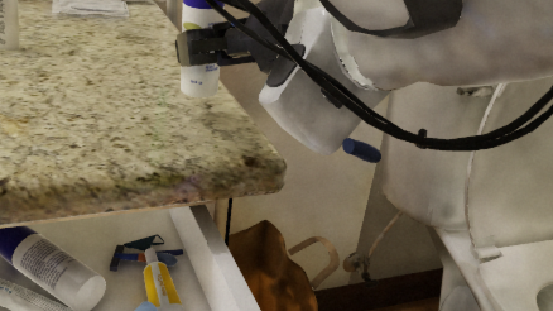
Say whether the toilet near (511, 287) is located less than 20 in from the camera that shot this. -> No.
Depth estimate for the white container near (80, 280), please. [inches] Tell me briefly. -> Depth: 18.8 in.
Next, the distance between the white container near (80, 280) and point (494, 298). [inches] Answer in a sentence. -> It's about 30.9 in.
